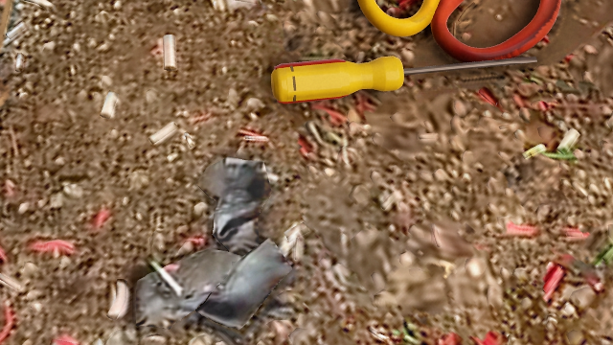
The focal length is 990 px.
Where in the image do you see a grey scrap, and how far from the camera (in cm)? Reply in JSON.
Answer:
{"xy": [239, 205], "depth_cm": 42.4}

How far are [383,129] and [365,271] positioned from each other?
0.223ft

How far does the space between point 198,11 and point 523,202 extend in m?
0.17

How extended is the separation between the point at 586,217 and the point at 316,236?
0.12 meters

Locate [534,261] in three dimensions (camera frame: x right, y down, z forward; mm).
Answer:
(99, 38, 430)

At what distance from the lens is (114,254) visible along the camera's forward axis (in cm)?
41.5

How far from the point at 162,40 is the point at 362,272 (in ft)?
0.47

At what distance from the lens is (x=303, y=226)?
0.42m

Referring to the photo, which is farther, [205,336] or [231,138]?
[231,138]

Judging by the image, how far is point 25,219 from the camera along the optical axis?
1.371 feet

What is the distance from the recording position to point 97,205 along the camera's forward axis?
423 millimetres

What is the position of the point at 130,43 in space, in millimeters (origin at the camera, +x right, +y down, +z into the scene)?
(-81, -59, 456)

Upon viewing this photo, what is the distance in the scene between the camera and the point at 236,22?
18.28 inches

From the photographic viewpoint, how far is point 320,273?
41.9 centimetres

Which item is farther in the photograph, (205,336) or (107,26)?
(107,26)

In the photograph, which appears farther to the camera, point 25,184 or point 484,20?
point 484,20

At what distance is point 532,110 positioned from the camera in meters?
0.46

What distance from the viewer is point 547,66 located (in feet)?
1.54

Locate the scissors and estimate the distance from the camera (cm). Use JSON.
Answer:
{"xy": [527, 36], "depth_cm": 46.3}
